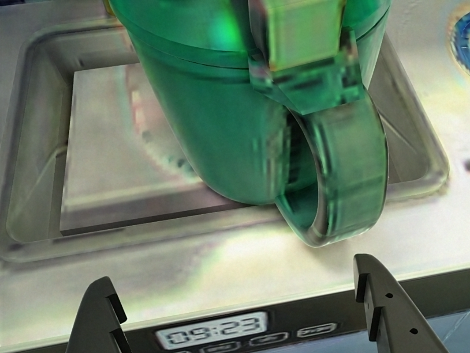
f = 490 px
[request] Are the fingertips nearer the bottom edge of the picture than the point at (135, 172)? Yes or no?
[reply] Yes.
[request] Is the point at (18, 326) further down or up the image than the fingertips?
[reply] In the image, the point at (18, 326) appears further down.
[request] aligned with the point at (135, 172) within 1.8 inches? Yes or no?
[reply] no
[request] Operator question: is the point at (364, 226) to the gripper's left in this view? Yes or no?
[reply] no
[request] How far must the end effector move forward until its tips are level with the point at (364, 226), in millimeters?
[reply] Still 47 millimeters.
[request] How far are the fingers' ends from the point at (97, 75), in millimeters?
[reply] Estimated at 216 millimeters.
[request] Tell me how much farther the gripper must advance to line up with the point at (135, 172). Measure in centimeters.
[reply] About 10.9 centimeters, forward only.
